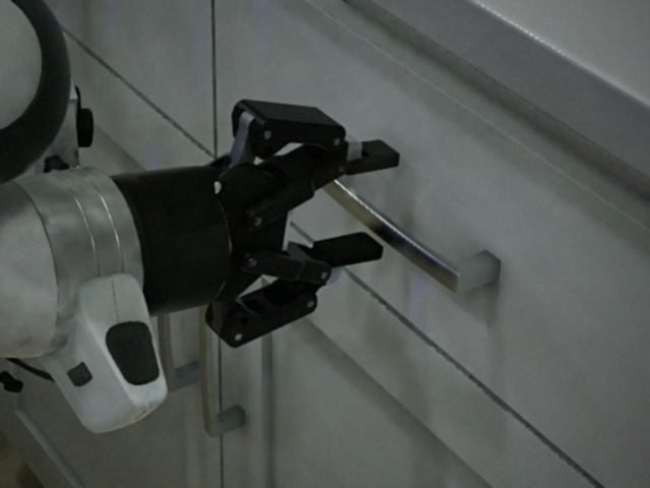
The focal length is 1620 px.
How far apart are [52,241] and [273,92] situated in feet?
0.981

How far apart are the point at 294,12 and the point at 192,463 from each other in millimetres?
489

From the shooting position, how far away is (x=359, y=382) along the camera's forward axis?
41.90 inches

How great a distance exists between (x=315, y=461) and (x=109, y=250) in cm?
42.1

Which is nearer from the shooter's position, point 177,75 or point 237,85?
point 237,85

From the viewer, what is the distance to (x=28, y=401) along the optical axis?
169.6 centimetres

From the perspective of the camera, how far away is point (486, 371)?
0.913 metres

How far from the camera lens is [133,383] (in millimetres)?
773

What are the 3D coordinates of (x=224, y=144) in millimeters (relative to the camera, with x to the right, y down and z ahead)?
(-69, -68, 1108)

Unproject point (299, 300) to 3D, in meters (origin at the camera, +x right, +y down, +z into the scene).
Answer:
(-0.014, 0.031, 0.901)

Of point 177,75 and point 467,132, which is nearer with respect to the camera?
point 467,132

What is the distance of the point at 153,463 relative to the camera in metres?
1.435

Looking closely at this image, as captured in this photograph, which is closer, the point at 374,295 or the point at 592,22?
the point at 592,22

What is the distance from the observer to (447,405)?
961mm

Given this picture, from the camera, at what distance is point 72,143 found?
844mm

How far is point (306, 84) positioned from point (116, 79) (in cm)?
28.5

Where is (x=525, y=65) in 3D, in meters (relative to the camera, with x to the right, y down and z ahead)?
(0.096, -0.085, 0.775)

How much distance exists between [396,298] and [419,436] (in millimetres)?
100

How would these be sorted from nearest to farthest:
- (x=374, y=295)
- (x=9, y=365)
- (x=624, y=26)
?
(x=624, y=26) → (x=374, y=295) → (x=9, y=365)

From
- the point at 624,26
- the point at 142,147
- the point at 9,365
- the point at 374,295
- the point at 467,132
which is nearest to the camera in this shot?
the point at 624,26

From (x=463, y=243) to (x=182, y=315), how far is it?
0.415 m

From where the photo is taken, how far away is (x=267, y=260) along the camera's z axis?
86.5cm

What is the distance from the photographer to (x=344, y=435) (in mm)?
1104
